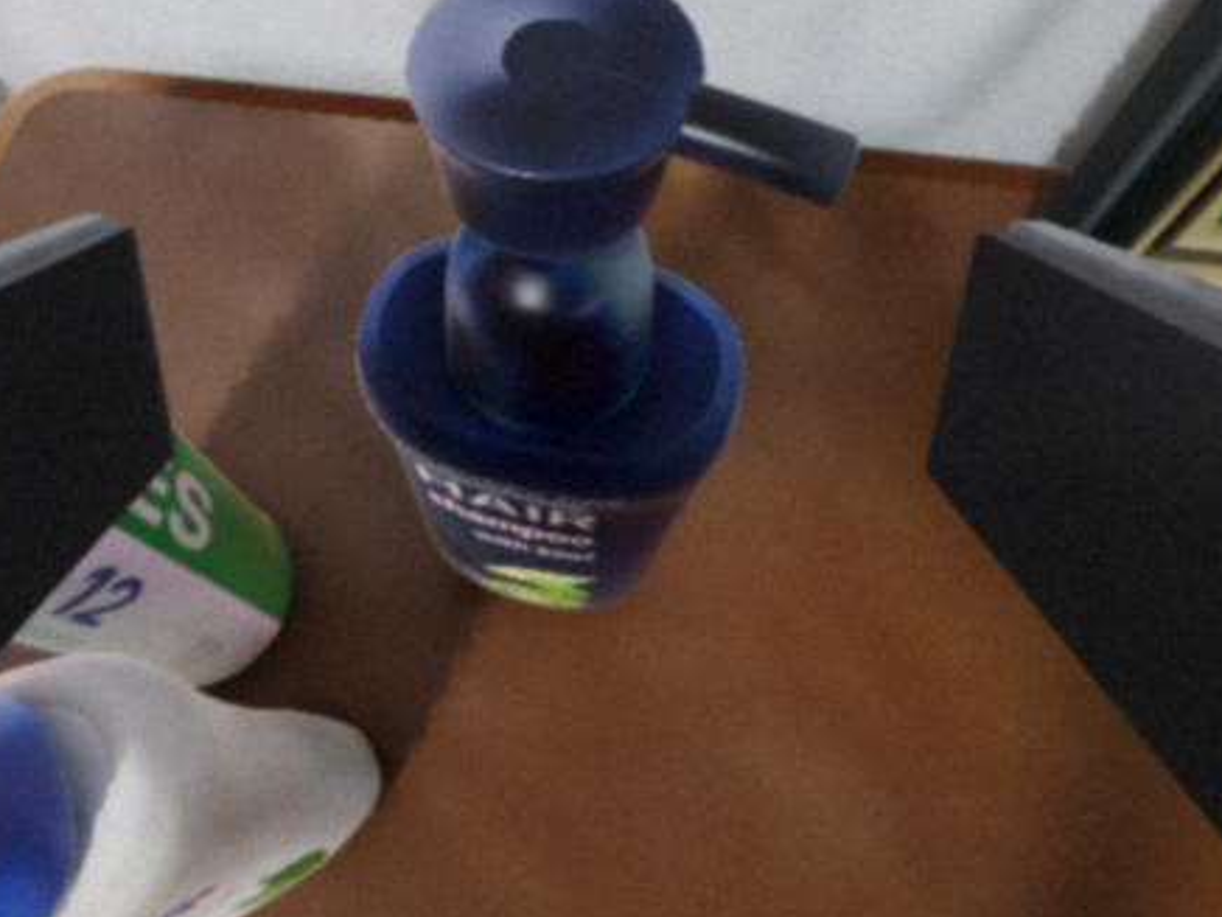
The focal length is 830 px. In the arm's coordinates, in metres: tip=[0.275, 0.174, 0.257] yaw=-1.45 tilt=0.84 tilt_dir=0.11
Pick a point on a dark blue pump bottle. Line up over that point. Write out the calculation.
Dark blue pump bottle: pixel (542, 534)
Going straight down, the gripper lands at: (537, 640)
Gap right in the image ≈ 0.000 m
Gap up in the image ≈ 0.007 m
Image right, in the arm's axes = (cos(yaw), sin(yaw)) = (cos(-1.45), sin(-1.45)) = (0.121, -0.993)
Image up, in the arm's axes = (-sin(yaw), cos(yaw)) = (0.993, 0.121)
Move = gap right * image right + gap up * image up = 0.000 * (0.121, -0.993) + 0.007 * (0.993, 0.121) = (0.007, 0.001) m
Goal = tip + move = (0.275, 0.174) + (0.007, 0.001) = (0.282, 0.175) m
Length of the move = sqrt(0.007^2 + 0.001^2) = 0.007 m
Lined up before the move (within 0.02 m)? 0.007 < 0.02, so yes
